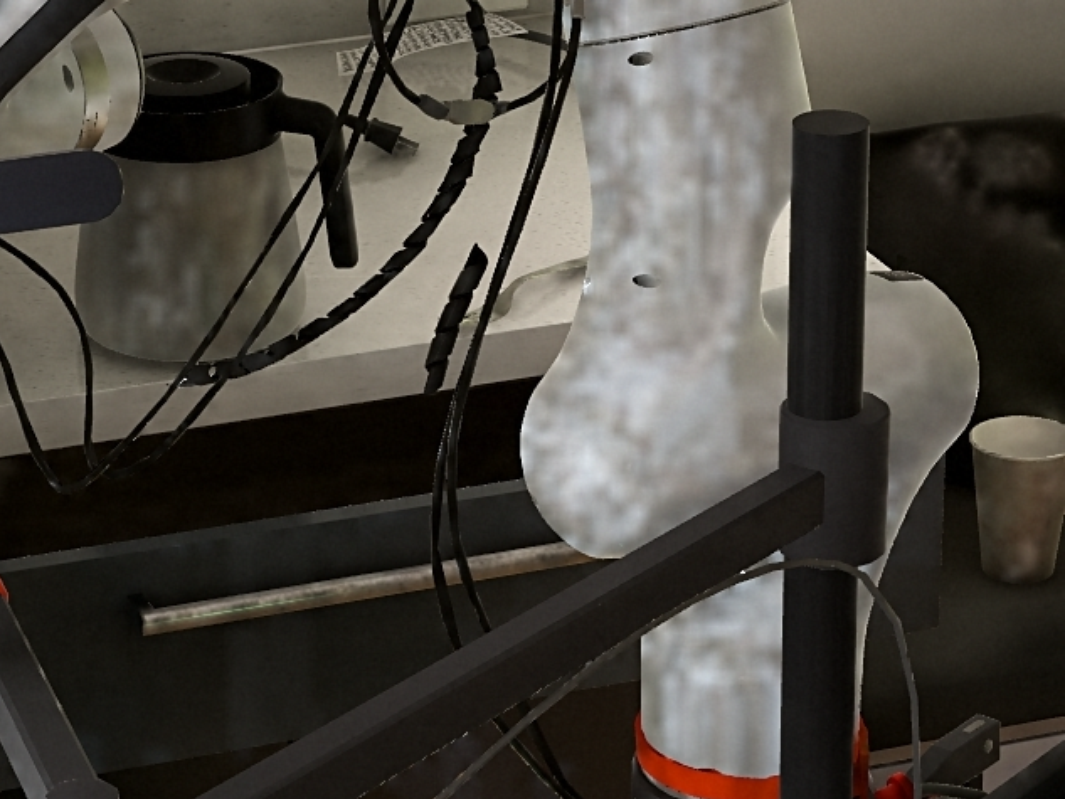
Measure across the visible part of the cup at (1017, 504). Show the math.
Actual size ~ 13.5 cm
Opposite edges: (1017, 415), (1017, 583)
Size in the image = 583 - 415 = 168 px
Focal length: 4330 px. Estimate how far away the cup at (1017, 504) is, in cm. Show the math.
Depth = focal length * actual size / size in the image = 4330 * 13.5 / 168 = 347.9 cm
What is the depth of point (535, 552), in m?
2.767
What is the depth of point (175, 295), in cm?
284.6
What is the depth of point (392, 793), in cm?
305.7
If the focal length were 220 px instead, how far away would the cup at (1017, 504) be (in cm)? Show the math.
Depth = focal length * actual size / size in the image = 220 * 13.5 / 168 = 17.7 cm
